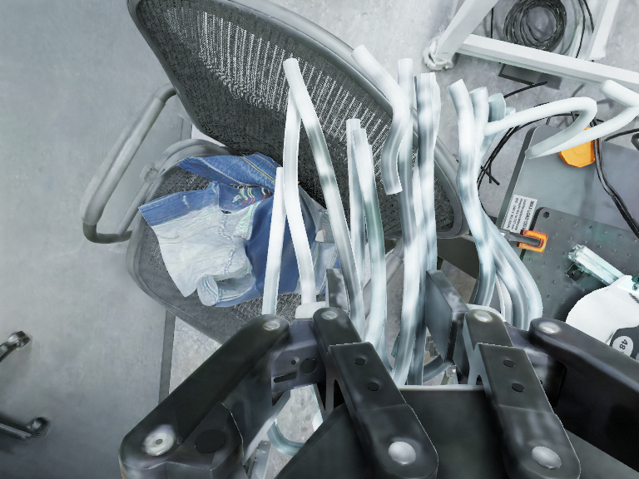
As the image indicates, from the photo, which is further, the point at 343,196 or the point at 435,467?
the point at 343,196

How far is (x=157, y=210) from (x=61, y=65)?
89.1cm

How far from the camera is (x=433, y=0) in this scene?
1312mm

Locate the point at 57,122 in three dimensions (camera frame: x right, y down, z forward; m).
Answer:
(-0.921, -0.411, 1.396)

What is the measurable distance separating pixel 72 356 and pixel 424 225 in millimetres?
1720

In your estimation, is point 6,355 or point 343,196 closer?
point 343,196

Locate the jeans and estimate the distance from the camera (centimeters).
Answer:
(185, 218), 87.1 centimeters

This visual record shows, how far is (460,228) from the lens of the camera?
52.0cm

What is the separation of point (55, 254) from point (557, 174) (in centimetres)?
159.0

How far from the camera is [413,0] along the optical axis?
1314 mm

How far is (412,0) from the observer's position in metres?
1.31

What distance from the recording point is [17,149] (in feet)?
4.63

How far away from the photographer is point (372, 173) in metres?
0.17

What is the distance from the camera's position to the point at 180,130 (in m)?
1.39

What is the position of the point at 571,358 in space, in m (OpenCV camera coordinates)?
(0.070, 0.033, 0.110)

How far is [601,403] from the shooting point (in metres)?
0.10

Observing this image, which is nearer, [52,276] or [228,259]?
[228,259]

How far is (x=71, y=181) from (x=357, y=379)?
5.319 ft
